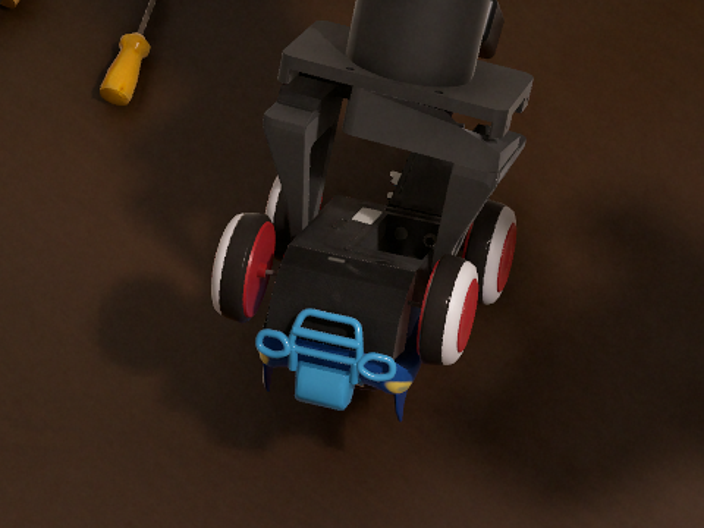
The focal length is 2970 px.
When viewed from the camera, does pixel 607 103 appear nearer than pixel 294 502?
No

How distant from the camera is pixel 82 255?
56.03 inches

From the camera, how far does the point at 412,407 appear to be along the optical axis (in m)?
1.384

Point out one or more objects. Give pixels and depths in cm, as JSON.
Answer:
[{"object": "small yellow screwdriver", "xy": [122, 85], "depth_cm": 144.8}, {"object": "black toy car", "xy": [370, 294], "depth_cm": 128.3}]

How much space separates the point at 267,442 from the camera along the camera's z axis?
1377 mm

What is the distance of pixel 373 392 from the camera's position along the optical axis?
54.63 inches

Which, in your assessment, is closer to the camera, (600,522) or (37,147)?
(600,522)

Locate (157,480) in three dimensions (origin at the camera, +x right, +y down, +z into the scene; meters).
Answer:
(-0.090, 0.100, 1.370)

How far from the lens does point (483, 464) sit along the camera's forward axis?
4.495ft

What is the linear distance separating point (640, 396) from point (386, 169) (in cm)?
17.0

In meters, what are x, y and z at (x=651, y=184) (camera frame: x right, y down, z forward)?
(0.145, -0.039, 1.435)

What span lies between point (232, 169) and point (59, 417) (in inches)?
6.02

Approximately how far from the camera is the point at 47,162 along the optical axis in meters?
1.447

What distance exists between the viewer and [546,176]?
1.438 metres

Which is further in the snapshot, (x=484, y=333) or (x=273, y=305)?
(x=484, y=333)

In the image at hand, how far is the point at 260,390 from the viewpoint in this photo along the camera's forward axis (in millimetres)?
1389

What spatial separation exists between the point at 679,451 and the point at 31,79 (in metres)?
0.370

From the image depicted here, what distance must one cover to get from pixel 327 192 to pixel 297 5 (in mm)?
108
